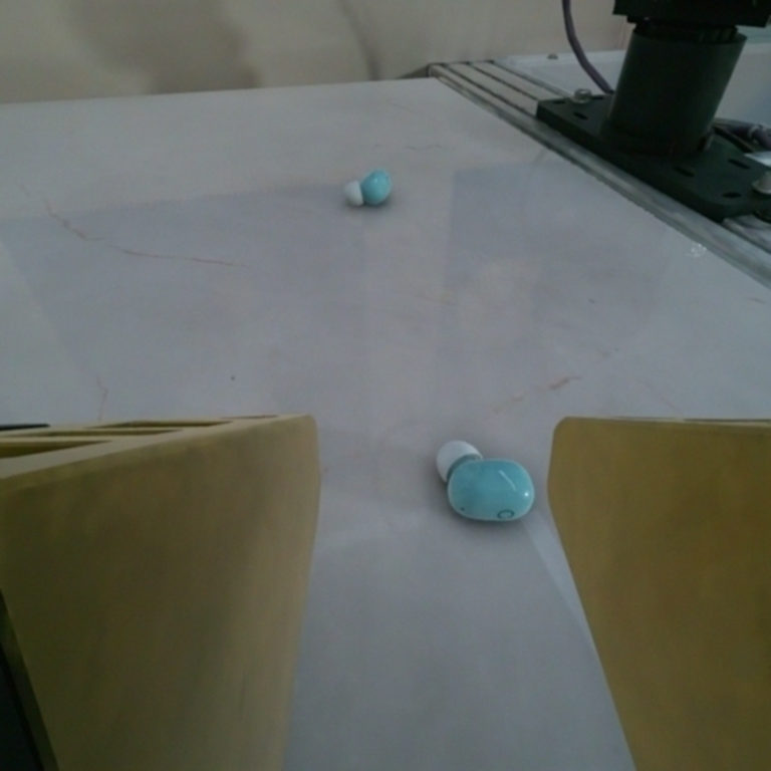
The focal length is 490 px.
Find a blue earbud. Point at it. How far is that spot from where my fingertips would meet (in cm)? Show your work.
Where the fingertips would meet: pixel (436, 453), depth ≈ 7.8 cm
Blue earbud: pixel (472, 475), depth ≈ 12.2 cm
Ahead = object depth − fingertip depth = 12.2 − 7.8 = 4.4 cm
Right of the fingertips ≈ 1.4 cm
Down from the fingertips ≈ 1.2 cm
Distance = √(ahead² + right² + down²) = √(4.4² + 1.4² + 1.2²) = 4.8 cm
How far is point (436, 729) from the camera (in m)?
0.10
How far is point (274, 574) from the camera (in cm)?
4.7
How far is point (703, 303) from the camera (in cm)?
20.4
